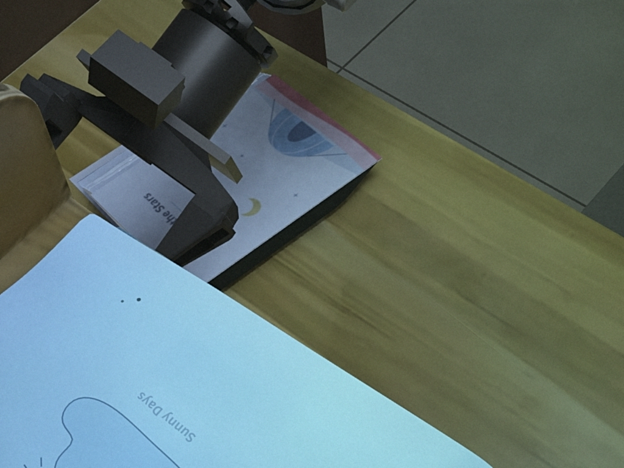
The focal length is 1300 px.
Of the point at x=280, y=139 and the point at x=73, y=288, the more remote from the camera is the point at x=280, y=139.
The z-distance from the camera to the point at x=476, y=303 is 37.2 inches.
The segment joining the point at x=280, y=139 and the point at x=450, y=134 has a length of 39.9 inches.
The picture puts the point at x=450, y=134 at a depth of 78.6 inches.
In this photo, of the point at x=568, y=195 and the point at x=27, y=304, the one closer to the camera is the point at x=27, y=304.
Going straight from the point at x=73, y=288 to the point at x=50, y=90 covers 7.1 inches.
